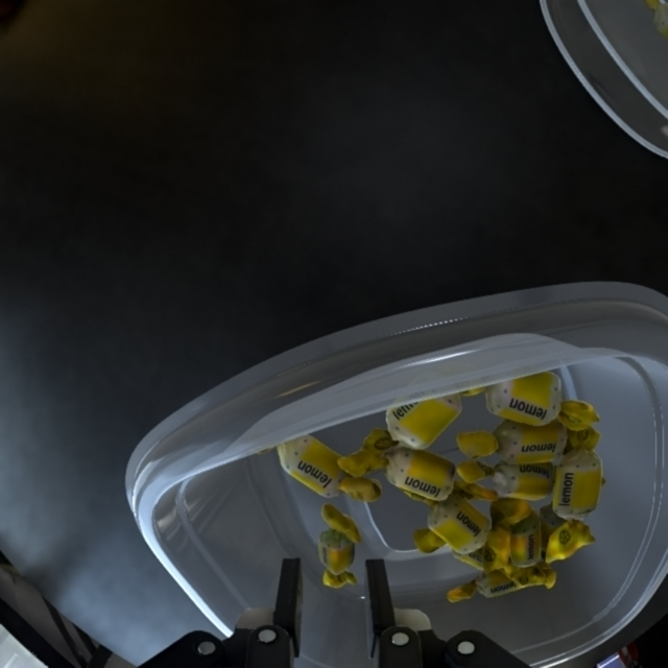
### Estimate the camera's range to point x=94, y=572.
20.9cm

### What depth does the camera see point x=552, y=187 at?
8.9cm

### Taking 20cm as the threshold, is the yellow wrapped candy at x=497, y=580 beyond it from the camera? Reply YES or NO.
NO

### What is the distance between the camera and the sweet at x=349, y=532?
11.6cm

